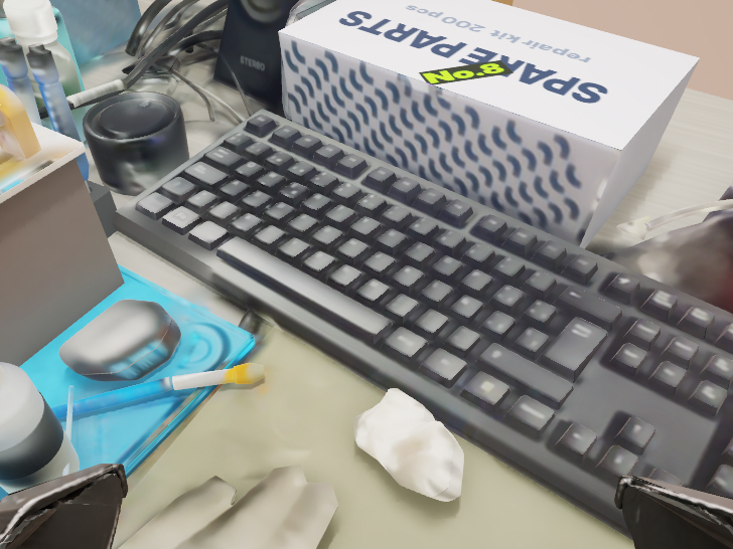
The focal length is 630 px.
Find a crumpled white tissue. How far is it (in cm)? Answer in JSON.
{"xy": [418, 448], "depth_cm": 27.5}
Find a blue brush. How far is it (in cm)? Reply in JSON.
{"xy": [155, 385], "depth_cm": 31.6}
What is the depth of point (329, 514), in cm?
26.4
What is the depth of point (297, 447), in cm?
30.5
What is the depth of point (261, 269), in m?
0.361
